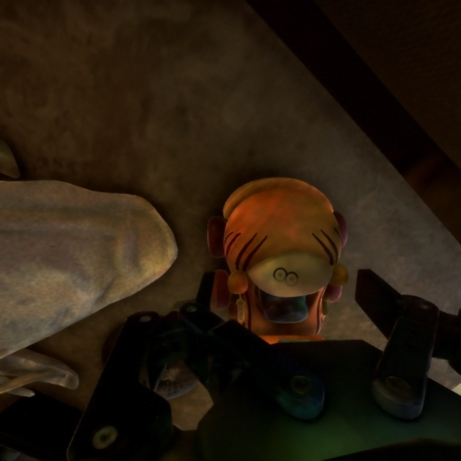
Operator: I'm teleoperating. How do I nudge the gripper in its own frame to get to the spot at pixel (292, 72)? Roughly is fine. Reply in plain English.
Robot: 1 centimetre right, 13 centimetres up and 4 centimetres forward, relative to the hand.
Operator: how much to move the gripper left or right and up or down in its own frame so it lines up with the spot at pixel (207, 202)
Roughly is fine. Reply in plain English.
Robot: The alignment correction needed for the spot at pixel (207, 202) in the gripper's frame is 5 centimetres left and 4 centimetres up.
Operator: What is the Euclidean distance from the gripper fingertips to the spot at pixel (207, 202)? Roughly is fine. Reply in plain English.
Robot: The fingertips are 8 centimetres from the spot at pixel (207, 202).
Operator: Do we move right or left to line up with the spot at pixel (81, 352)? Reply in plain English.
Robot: The answer is left.
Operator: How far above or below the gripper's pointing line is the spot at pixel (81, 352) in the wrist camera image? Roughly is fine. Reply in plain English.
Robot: Jog 9 centimetres down.
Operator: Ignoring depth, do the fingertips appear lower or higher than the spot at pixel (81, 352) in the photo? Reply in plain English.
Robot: The fingertips are higher in the photo.
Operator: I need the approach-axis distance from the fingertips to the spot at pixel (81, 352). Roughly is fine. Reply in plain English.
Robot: About 4 centimetres, forward only.
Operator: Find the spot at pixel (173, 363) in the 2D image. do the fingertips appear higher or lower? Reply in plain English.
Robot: In the 2D image, the fingertips appear higher than the spot at pixel (173, 363).
